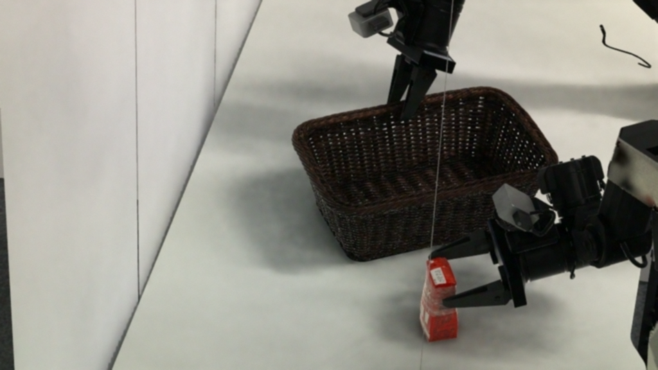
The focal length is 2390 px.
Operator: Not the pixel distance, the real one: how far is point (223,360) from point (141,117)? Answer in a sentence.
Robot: I get 30 cm.
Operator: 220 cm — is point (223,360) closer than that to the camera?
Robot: Nope.
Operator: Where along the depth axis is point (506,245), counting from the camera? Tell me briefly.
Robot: Roughly 275 cm from the viewpoint.
